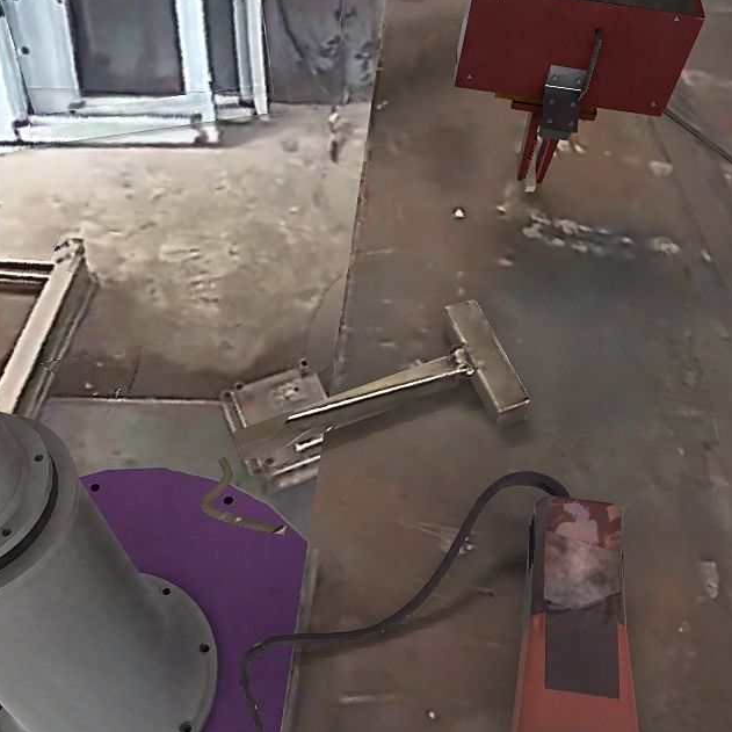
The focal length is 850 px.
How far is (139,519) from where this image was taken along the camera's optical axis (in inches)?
42.81

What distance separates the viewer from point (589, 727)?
41.4 centimetres

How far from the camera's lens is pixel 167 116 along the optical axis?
2045 millimetres

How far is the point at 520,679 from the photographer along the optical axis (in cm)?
45.3

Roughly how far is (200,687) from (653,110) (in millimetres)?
743

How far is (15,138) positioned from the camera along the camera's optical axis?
2002 millimetres

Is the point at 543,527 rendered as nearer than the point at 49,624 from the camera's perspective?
Yes

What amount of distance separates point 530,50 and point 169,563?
736 mm

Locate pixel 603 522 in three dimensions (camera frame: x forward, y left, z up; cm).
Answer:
(48.0, -13.4, -8.8)

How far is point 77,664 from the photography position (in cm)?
72.7

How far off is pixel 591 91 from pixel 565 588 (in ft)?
1.244

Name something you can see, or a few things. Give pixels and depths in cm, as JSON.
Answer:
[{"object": "black power cord", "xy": [534, 477], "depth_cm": 50.9}, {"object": "red angle grinder", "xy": [564, 658], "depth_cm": 43.4}]

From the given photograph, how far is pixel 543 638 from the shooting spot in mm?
442

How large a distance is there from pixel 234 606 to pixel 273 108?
4.636 feet

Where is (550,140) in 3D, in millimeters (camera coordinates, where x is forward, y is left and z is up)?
(692, -150, 183)

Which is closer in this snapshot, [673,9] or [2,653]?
[673,9]

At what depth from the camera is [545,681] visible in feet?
1.401

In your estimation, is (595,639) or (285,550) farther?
(285,550)
